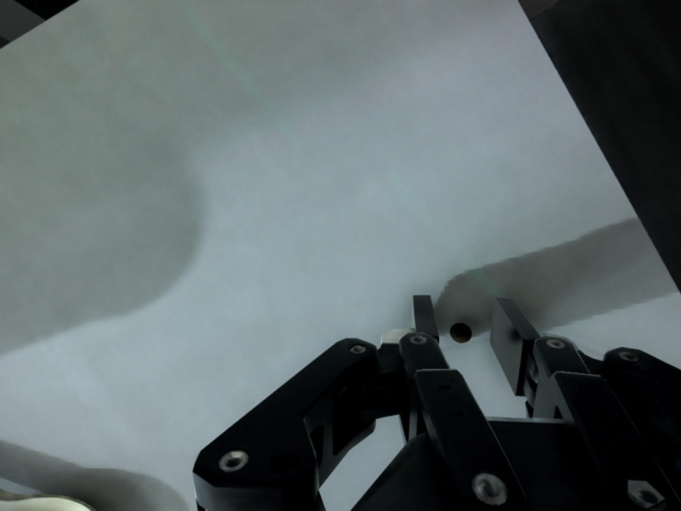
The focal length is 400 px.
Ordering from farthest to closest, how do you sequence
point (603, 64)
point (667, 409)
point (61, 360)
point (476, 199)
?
point (603, 64), point (61, 360), point (476, 199), point (667, 409)

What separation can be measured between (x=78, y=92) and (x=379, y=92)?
0.13 m

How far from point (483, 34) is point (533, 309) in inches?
4.64

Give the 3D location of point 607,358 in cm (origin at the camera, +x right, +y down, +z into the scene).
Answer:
(7.7, 3.0, 11.0)

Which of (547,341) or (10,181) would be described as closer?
(547,341)

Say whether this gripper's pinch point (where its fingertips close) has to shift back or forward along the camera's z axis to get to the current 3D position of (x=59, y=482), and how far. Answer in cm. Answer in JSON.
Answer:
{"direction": "forward", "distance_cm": 2.8}

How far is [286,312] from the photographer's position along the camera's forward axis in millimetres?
178

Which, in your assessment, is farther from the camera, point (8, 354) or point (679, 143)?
point (679, 143)

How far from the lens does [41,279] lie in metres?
0.19

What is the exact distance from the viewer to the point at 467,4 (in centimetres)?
16.5

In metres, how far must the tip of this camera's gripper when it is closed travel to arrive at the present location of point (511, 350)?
0.03

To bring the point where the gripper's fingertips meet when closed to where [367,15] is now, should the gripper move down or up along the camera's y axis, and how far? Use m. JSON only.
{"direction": "up", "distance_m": 0.127}

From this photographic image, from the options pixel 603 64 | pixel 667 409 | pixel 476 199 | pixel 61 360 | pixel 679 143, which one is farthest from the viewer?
pixel 603 64

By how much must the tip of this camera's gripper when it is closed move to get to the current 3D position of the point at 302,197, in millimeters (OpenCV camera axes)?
(-66, -51, 11)

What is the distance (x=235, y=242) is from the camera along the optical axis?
0.18 meters

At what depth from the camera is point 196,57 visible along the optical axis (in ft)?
0.59

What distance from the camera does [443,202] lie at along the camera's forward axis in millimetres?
168

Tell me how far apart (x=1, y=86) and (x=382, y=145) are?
0.17 metres

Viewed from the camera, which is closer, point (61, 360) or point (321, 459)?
point (321, 459)

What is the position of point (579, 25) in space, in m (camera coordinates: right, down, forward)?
(0.250, -0.240, 0.398)

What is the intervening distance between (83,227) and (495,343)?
0.599 ft

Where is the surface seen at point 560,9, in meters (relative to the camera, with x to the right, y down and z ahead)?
(0.235, -0.262, 0.410)

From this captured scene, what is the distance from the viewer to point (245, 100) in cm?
17.8

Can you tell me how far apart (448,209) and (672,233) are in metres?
0.39

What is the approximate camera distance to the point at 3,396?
195 mm

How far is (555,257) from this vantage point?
0.535ft

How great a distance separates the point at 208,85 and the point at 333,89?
5.4 cm
